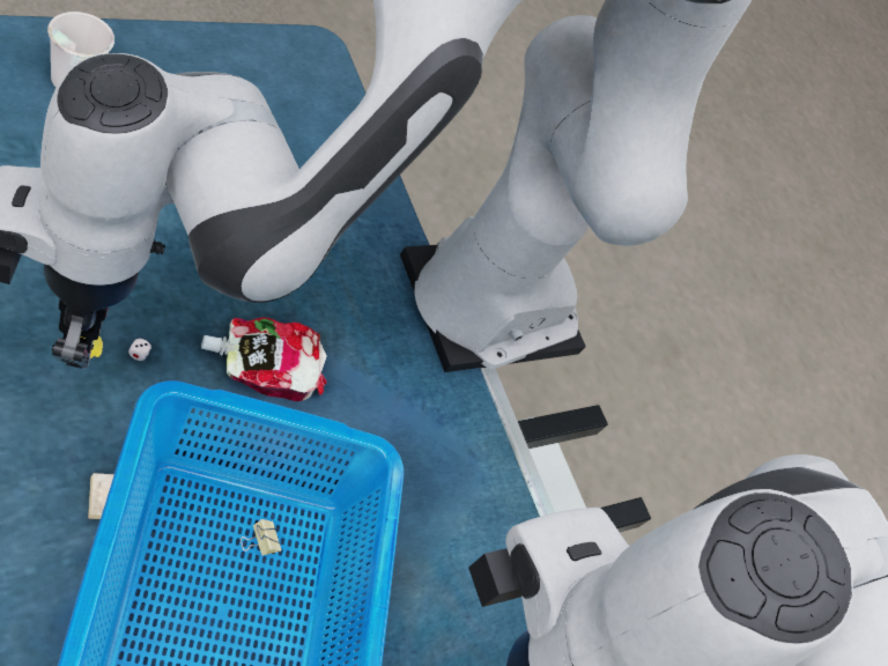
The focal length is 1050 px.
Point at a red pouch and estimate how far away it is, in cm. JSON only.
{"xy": [272, 353], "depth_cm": 114.6}
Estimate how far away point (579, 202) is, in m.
1.010
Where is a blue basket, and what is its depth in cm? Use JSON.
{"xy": [117, 522], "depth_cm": 90.1}
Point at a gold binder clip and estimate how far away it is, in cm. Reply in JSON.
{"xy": [264, 532], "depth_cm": 104.0}
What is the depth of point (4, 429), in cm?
101.0
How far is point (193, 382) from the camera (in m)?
1.115
